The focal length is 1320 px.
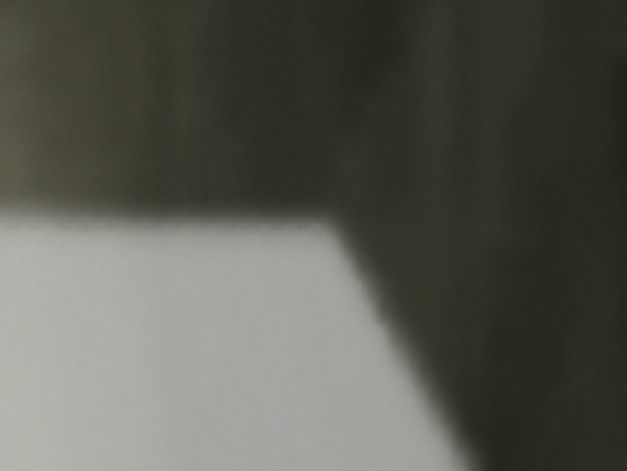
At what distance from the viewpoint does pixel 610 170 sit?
0.79 inches

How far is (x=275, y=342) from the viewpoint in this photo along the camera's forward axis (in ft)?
0.070

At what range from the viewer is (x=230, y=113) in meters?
0.019

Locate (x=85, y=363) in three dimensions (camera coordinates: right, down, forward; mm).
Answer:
(-4, 2, 23)

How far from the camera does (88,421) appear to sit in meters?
0.023

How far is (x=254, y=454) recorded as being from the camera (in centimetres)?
2.3

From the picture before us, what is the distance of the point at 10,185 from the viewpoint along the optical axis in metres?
0.021

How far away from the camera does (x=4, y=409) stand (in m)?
0.024

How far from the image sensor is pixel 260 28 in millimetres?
18

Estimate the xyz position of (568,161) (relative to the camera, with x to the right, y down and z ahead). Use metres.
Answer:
(0.004, -0.001, 0.020)

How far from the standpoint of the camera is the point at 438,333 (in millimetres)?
21

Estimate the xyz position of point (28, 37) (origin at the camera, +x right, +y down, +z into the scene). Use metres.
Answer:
(-0.004, -0.003, 0.019)
